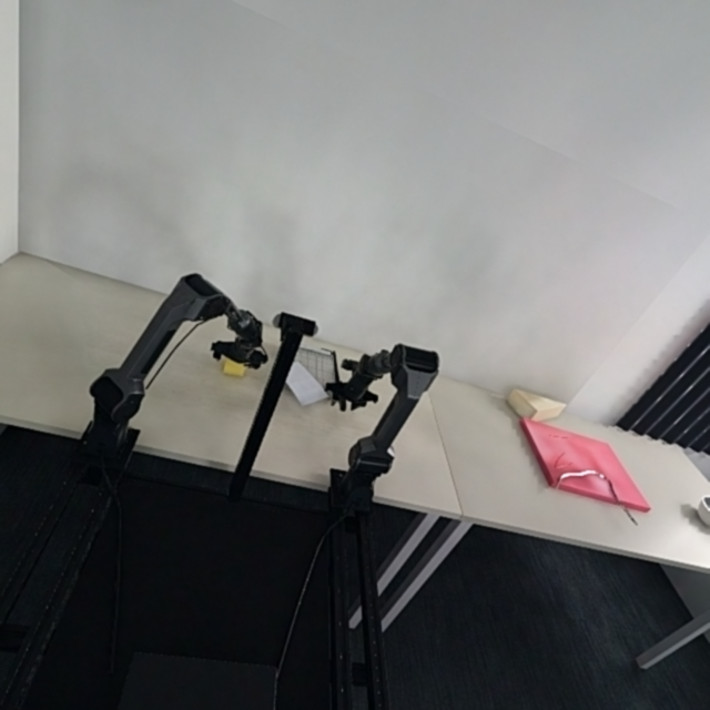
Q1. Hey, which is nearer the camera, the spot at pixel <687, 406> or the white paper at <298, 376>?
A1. The white paper at <298, 376> is nearer the lens.

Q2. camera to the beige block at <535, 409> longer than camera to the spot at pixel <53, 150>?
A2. Yep

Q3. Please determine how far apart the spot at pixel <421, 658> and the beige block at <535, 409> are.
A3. My estimate is 103cm.

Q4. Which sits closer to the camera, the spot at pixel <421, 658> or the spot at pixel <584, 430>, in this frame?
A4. The spot at pixel <421, 658> is closer to the camera.

